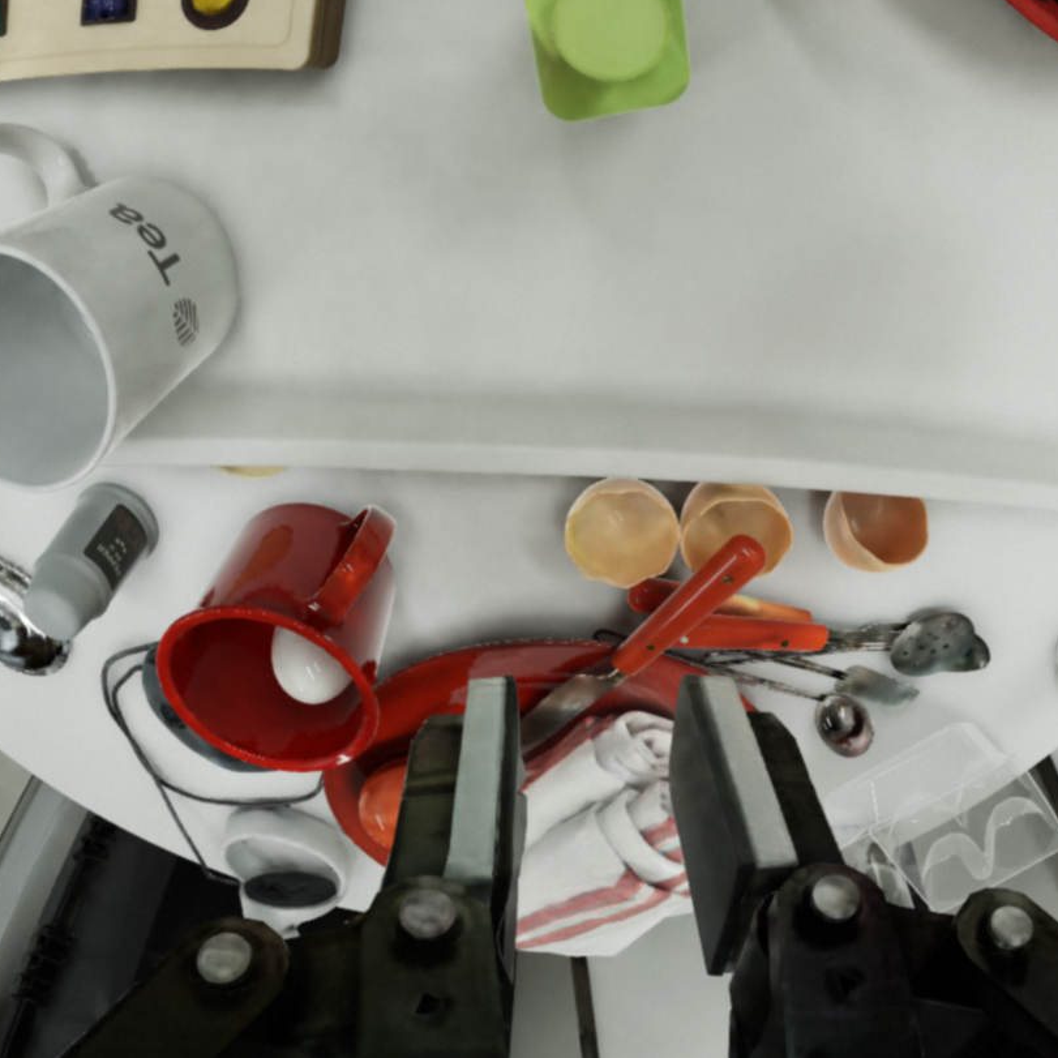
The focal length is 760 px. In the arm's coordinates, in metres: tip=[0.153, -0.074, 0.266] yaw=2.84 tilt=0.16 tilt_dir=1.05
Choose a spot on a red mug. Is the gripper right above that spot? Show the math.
Red mug: at (273, 561)
Spot straight below the gripper: (577, 313)
Gap right in the image ≈ -0.115 m
Gap up in the image ≈ -0.083 m
Image right, in the arm's axes = (cos(yaw), sin(yaw)) = (cos(2.84), sin(2.84)) = (-0.955, 0.297)
Image up, in the arm's axes = (-sin(yaw), cos(yaw)) = (-0.297, -0.955)
Move = gap right × image right + gap up × image up = -0.115 × (-0.955, 0.297) + (-0.083) × (-0.297, -0.955) = (0.134, 0.045) m
Target = tip + move = (0.153, -0.074) + (0.134, 0.045) = (0.287, -0.029) m
Distance to move = √(0.134² + 0.045²) = 0.141 m
Lined up (within 0.02 m)? 0.141 ≥ 0.02, so no
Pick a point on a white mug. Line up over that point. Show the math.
White mug: at (72, 375)
Spot straight below the gripper: (577, 313)
Gap right in the image ≈ -0.189 m
Gap up in the image ≈ -0.004 m
Image right, in the arm's axes = (cos(yaw), sin(yaw)) = (cos(2.84), sin(2.84)) = (-0.955, 0.297)
Image up, in the arm's axes = (-sin(yaw), cos(yaw)) = (-0.297, -0.955)
Move = gap right × image right + gap up × image up = -0.189 × (-0.955, 0.297) + (-0.004) × (-0.297, -0.955) = (0.182, -0.052) m
Target = tip + move = (0.153, -0.074) + (0.182, -0.052) = (0.335, -0.126) m
Distance to move = √(0.182² + (-0.052)²) = 0.189 m
Already lined up (within 0.02 m)? 0.189 ≥ 0.02, so no
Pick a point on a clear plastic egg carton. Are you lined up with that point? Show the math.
Clear plastic egg carton: at (969, 825)
Spot straight below the gripper: (577, 313)
Gap right in the image ≈ 0.262 m
Gap up in the image ≈ -0.289 m
Image right, in the arm's axes = (cos(yaw), sin(yaw)) = (cos(2.84), sin(2.84)) = (-0.955, 0.297)
Image up, in the arm's axes = (-sin(yaw), cos(yaw)) = (-0.297, -0.955)
Move = gap right × image right + gap up × image up = 0.262 × (-0.955, 0.297) + (-0.289) × (-0.297, -0.955) = (-0.164, 0.354) m
Target = tip + move = (0.153, -0.074) + (-0.164, 0.354) = (-0.011, 0.280) m
Distance to move = √((-0.164)² + 0.354²) = 0.390 m
Lined up (within 0.02 m)? 0.390 ≥ 0.02, so no
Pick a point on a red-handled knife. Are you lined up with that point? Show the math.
Red-handled knife: at (715, 573)
Spot straight below the gripper: (577, 313)
Gap right in the image ≈ 0.053 m
Gap up in the image ≈ -0.084 m
Image right, in the arm's axes = (cos(yaw), sin(yaw)) = (cos(2.84), sin(2.84)) = (-0.955, 0.297)
Image up, in the arm's axes = (-sin(yaw), cos(yaw)) = (-0.297, -0.955)
Move = gap right × image right + gap up × image up = 0.053 × (-0.955, 0.297) + (-0.084) × (-0.297, -0.955) = (-0.026, 0.096) m
Target = tip + move = (0.153, -0.074) + (-0.026, 0.096) = (0.127, 0.022) m
Distance to move = √((-0.026)² + 0.096²) = 0.099 m
Lined up (within 0.02 m)? 0.099 ≥ 0.02, so no
